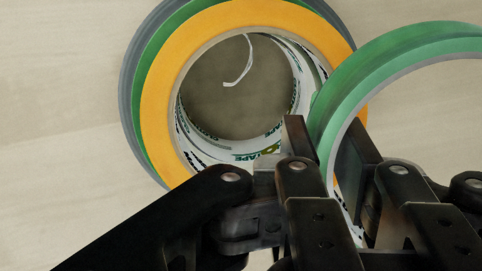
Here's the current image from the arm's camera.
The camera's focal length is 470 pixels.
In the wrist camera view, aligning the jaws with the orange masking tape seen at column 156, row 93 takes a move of 6.6 cm left and 0.3 cm up.
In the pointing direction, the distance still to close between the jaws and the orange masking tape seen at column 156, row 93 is 4.3 cm.
